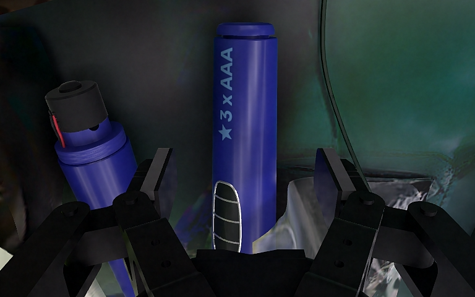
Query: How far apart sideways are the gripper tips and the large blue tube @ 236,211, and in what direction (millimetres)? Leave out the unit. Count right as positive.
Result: -4
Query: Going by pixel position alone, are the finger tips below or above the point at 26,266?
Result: Above
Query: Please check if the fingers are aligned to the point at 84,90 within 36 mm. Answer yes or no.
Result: No
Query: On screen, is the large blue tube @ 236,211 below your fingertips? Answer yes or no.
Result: Yes
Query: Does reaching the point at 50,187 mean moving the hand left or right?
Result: left
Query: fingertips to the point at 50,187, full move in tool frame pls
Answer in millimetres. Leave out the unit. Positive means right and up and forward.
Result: [-112, -33, 34]
